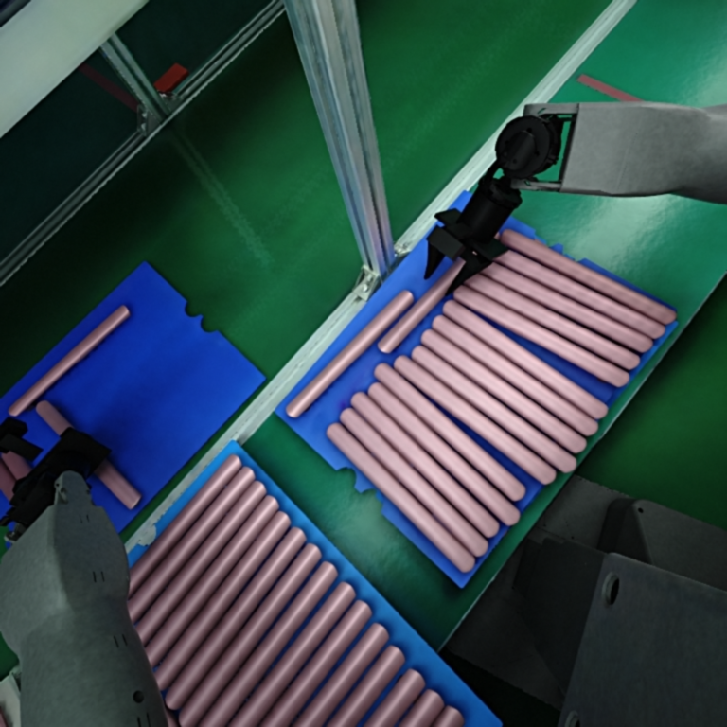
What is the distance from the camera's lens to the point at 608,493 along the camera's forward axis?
1.022m

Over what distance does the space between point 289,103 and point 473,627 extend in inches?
49.16

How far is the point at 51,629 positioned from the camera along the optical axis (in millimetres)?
394

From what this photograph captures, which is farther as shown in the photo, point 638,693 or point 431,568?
point 431,568

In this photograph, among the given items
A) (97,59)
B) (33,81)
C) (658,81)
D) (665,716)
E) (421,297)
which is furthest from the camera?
(97,59)

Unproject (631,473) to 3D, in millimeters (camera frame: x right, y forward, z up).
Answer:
(805, 1250, -331)

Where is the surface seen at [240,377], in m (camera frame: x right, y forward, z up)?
(-0.210, 0.714, -0.023)

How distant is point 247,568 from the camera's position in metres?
0.551

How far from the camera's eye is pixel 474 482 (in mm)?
563

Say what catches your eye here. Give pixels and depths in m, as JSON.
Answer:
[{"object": "pink rod", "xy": [310, 589], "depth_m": 0.532}]

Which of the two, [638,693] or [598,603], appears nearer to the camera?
[638,693]

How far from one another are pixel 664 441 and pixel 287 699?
49.82 inches

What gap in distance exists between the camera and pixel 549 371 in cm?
58.7

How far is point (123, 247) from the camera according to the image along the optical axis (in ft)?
2.760

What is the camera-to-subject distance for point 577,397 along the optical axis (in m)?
0.569

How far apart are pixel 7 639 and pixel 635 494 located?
1423 mm

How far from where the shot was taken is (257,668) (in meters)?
0.521

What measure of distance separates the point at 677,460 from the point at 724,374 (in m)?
0.317
